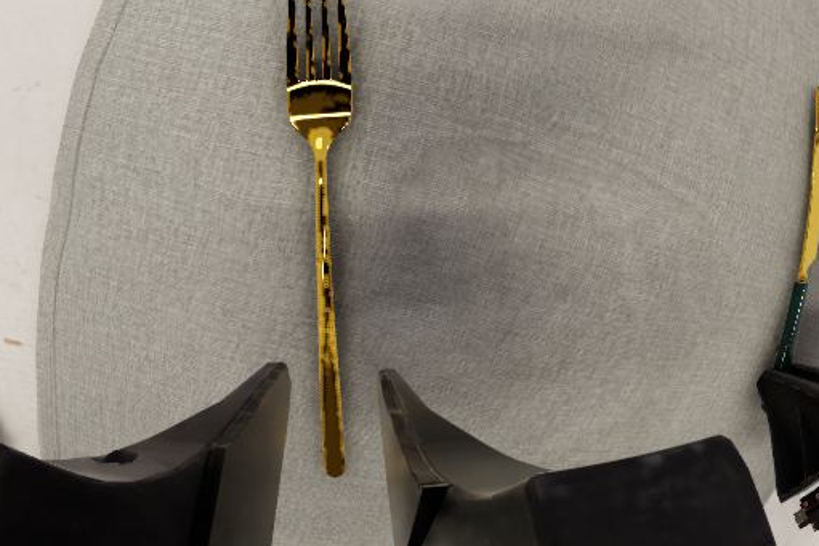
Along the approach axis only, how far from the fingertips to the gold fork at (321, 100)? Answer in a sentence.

The forward offset of the gold fork at (321, 100) from the gripper's fingertips along the gripper's pointing direction is 0.080 metres.

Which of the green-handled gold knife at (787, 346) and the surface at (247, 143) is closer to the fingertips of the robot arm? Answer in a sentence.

For the green-handled gold knife at (787, 346) versus the surface at (247, 143), the item nearer the tool tip is the surface at (247, 143).

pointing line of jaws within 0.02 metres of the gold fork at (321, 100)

Nope.

